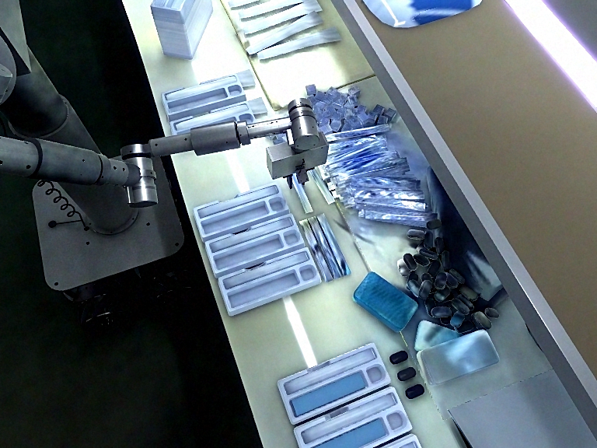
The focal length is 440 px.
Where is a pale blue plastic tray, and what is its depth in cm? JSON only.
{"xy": [184, 105], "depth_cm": 132.6}
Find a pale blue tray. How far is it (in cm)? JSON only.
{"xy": [280, 288], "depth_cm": 109.1}
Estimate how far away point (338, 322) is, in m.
1.062
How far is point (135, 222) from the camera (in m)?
1.627
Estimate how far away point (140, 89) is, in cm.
228.6
